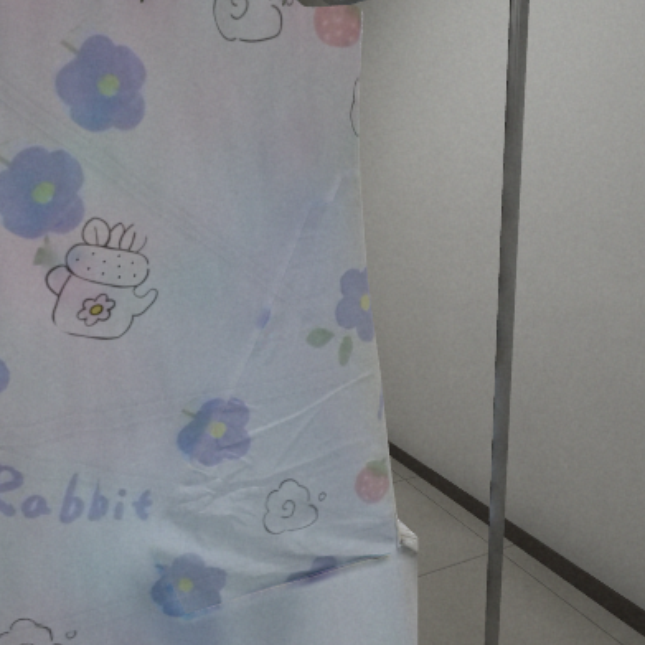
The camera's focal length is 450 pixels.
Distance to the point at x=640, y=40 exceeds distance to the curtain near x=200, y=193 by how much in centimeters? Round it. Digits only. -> 82
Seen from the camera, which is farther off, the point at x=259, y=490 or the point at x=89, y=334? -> point at x=259, y=490
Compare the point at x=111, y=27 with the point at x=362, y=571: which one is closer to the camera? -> point at x=111, y=27
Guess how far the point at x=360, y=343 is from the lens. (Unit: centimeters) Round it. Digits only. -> 75
